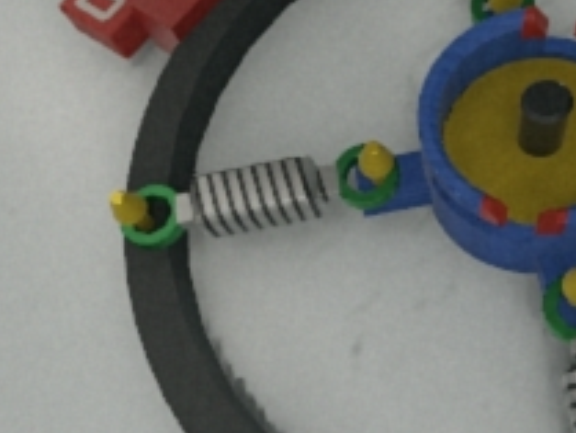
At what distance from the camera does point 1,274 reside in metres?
0.204

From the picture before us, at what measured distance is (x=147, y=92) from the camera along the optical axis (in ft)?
0.723

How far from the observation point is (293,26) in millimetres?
216

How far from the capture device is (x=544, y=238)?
5.32 inches

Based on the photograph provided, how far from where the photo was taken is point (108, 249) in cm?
19.7

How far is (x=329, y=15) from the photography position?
21.4cm

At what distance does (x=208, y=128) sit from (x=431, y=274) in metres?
0.088

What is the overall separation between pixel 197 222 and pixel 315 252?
3.4cm

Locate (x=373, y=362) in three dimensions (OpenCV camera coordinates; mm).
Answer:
(23, 39, 159)

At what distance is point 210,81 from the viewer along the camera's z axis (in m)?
0.204

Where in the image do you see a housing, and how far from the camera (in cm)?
[458,64], 15.5 cm

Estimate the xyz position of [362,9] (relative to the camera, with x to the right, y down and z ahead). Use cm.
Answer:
(2.6, -6.7, 21.2)

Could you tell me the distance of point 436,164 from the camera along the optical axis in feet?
0.467

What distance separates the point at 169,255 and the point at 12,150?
8.3 cm
